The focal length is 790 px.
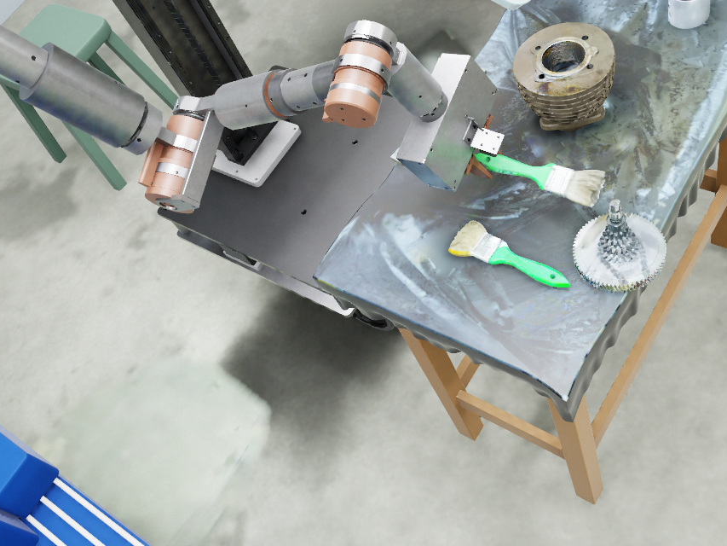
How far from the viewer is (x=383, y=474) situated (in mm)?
1693

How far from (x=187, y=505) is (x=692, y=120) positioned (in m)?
1.334

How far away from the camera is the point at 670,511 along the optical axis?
1486mm

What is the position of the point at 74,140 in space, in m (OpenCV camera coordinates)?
(-0.971, -0.446, 2.634)

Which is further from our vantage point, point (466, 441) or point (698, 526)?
point (466, 441)

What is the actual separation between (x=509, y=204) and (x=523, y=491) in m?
0.731

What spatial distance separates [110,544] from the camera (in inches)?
58.72

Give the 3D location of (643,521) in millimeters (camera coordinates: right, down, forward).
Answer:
(526, 466, 1491)

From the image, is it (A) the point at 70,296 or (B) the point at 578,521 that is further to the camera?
(A) the point at 70,296

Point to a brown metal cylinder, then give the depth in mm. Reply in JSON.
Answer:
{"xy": [568, 96], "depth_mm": 1034}

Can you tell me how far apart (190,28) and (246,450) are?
937 millimetres

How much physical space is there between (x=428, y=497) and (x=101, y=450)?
2.768ft

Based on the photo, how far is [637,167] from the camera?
1.066 m

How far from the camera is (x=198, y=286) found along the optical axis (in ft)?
6.991

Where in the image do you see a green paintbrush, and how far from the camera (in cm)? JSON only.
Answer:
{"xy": [566, 187], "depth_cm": 99.5}

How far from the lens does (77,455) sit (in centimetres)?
196.5

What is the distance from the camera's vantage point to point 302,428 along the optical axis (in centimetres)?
181.1

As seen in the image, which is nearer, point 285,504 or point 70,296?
point 285,504

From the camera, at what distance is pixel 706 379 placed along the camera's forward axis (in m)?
1.592
